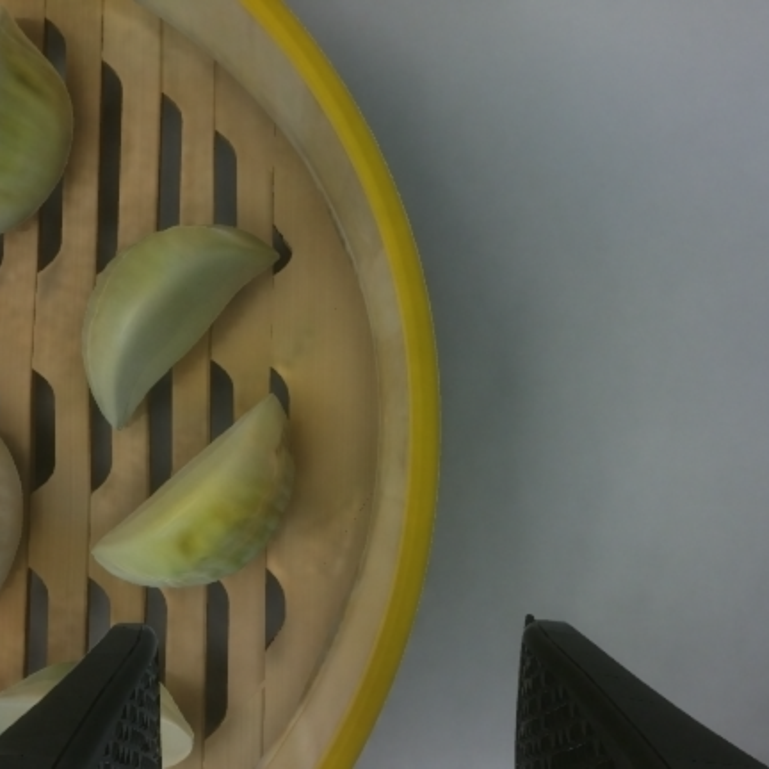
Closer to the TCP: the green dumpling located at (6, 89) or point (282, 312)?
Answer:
point (282, 312)
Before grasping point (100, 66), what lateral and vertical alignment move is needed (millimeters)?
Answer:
53 to the left and 88 up
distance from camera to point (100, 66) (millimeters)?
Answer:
212
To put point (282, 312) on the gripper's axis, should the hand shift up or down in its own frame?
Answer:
up
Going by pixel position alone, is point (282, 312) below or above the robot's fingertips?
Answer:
above
